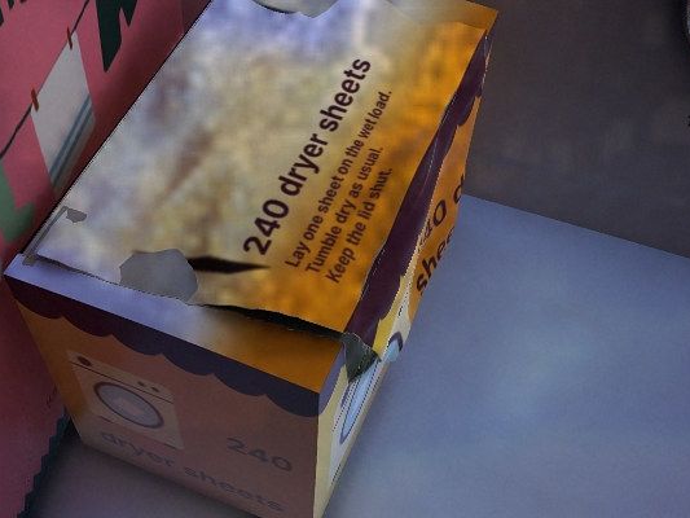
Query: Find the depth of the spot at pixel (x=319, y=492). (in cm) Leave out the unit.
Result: 33.3
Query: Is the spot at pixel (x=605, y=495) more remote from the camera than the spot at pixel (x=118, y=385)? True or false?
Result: True
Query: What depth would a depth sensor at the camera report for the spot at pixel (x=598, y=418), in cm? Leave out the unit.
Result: 39.7
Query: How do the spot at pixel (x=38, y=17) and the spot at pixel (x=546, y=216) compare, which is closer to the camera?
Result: spot at pixel (x=38, y=17)
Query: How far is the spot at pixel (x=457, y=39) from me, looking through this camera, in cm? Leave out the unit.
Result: 33.7
